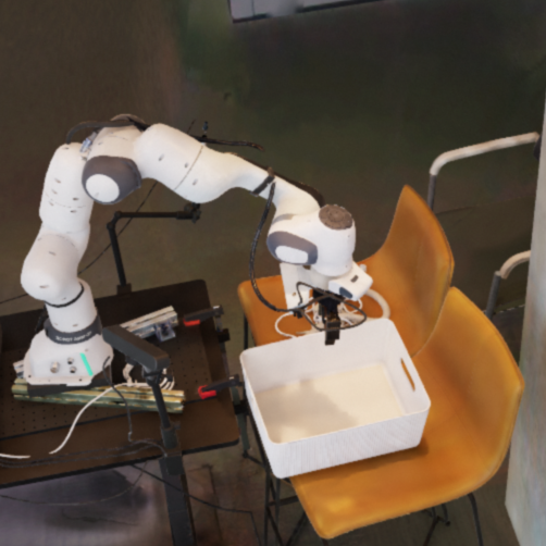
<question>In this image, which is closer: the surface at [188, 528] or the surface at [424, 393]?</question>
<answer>surface at [424, 393]</answer>
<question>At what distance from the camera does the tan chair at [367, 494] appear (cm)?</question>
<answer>252</answer>
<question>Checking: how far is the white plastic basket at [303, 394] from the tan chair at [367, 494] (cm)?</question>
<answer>34</answer>
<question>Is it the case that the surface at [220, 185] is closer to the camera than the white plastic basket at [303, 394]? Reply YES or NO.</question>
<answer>YES.</answer>
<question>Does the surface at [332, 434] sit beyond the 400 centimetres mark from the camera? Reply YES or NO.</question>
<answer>NO.</answer>
